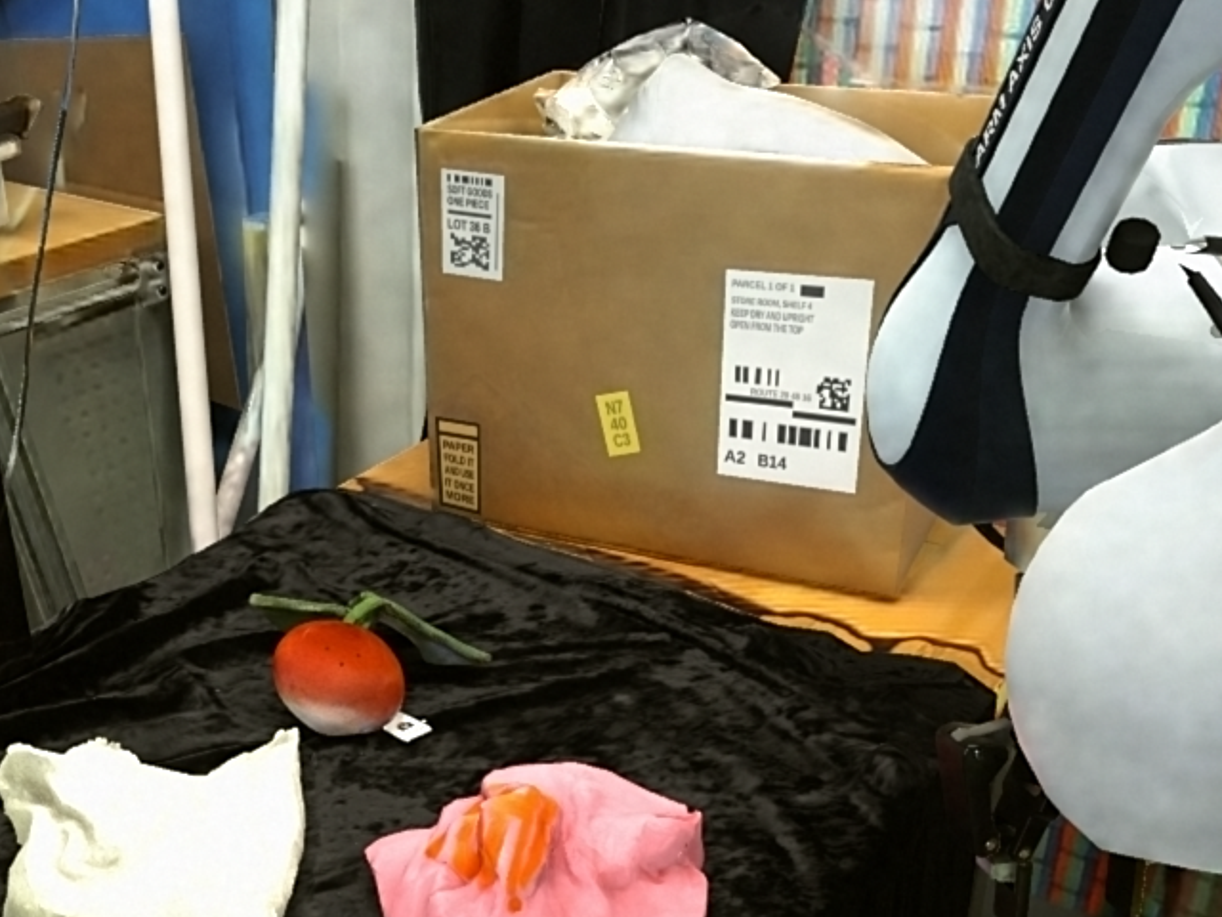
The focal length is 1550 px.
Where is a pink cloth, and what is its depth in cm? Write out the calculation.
Pixel: (487, 862)
Edges: (374, 874), (704, 874)
Size in pixels = 704 - 374 = 330 px
Physical size ≈ 17.6 cm
Depth = focal length × physical size / size in pixels = 1550 × 17.6 / 330 = 82.7 cm
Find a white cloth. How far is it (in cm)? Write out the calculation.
Pixel: (77, 895)
Edges: (19, 853), (303, 839)
Size in pixels = √((303 - 19)² + (853 - 839)²) = 284 px
Physical size ≈ 15.6 cm
Depth = focal length × physical size / size in pixels = 1550 × 15.6 / 284 = 85.1 cm
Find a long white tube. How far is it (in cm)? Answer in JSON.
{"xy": [197, 400], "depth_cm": 179.8}
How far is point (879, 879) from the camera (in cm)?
90.2
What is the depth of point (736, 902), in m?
0.844
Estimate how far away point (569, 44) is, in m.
1.468
